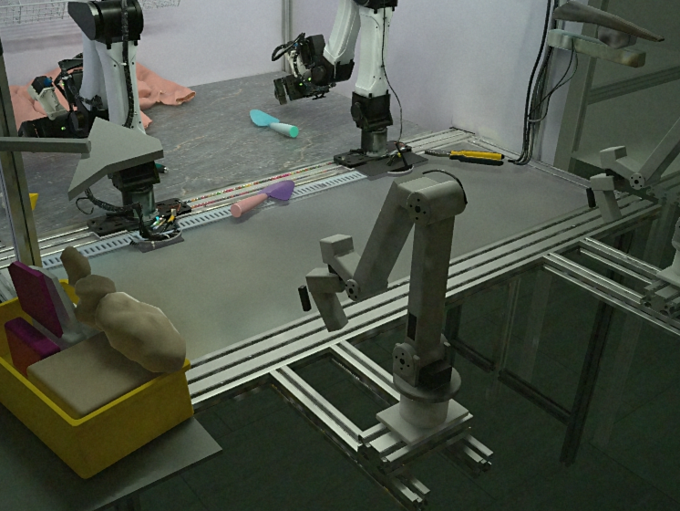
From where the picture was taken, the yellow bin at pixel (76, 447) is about 0.85 m away.
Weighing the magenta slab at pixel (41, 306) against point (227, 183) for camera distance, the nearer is the magenta slab at pixel (41, 306).
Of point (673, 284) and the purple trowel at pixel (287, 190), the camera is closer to point (673, 284).
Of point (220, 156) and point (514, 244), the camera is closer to point (514, 244).
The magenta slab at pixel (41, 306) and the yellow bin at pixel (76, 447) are 0.23 m apart.
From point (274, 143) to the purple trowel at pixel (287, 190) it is 0.31 m.
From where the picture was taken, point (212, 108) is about 2.11 m away.
